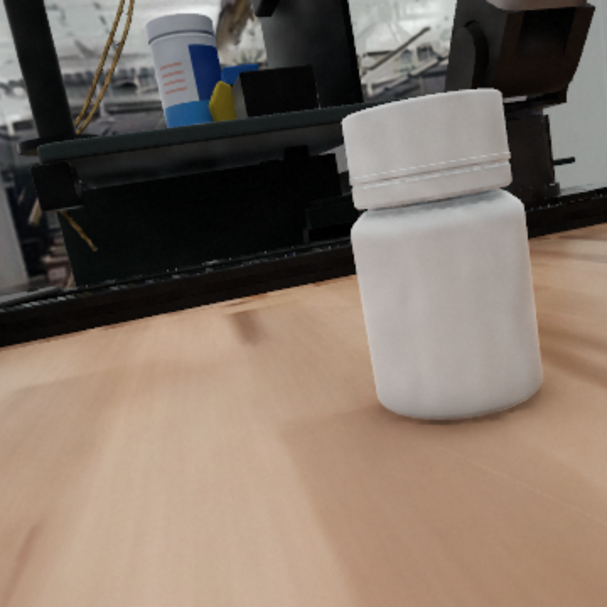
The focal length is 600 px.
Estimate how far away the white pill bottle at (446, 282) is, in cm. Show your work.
Physical size ≈ 4.9 cm
Edges: (433, 200), (469, 417)
Apparent size = √((469 - 433)² + (417 - 200)²) = 220 px
Distance from the camera = focal length · physical size / apparent size = 600 · 4.9 / 220 = 13.4 cm
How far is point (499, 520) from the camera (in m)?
0.10
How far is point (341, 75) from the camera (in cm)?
85.7
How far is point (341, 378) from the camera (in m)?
0.18
